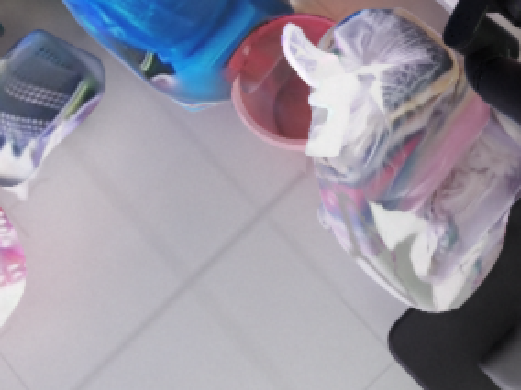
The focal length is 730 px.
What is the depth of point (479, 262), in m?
1.751
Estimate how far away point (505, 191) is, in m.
1.670
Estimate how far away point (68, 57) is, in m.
2.200
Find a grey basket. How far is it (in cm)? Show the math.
Position in the image: (2, 140)
Endpoints: (1, 80), (62, 139)
Size in pixels = √((62 - 1)² + (139 - 80)²) = 85 px
Physical size ≈ 24.9 cm
Distance = focal length · physical size / size in pixels = 730 · 24.9 / 85 = 213.8 cm
